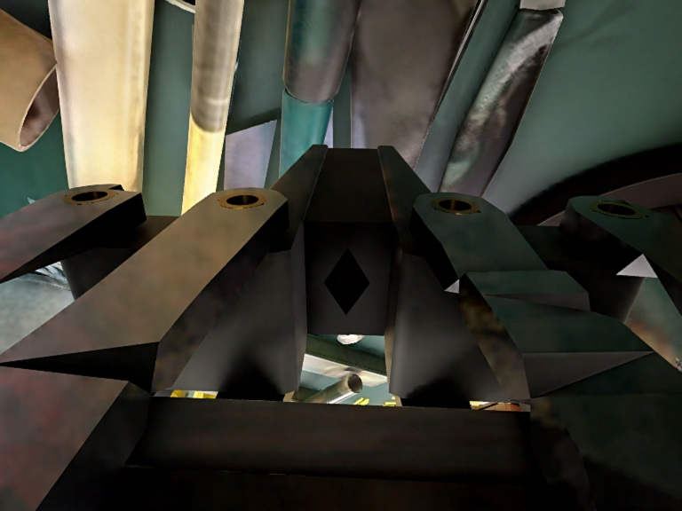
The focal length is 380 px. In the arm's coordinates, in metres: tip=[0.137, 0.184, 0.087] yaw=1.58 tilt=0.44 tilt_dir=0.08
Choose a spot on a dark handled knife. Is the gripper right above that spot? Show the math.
Dark handled knife: pixel (512, 66)
Spot straight below the gripper: (349, 43)
Offset right in the image: about 0.070 m
Offset up in the image: about -0.006 m
Image right, in the arm's axes = (cos(yaw), sin(yaw)) = (cos(1.58), sin(1.58)) = (-0.009, 1.000)
Image up, in the arm's axes = (-sin(yaw), cos(yaw)) = (-1.000, -0.009)
Move = offset right * image right + offset up * image up = 0.070 * (-0.009, 1.000) + (-0.006) * (-1.000, -0.009) = (0.005, 0.070) m
Goal = tip + move = (0.137, 0.184) + (0.005, 0.070) = (0.142, 0.254) m
Length of the move = sqrt(0.005^2 + 0.070^2) = 0.070 m
Lined up (within 0.02 m)? 0.070 >= 0.02, so no
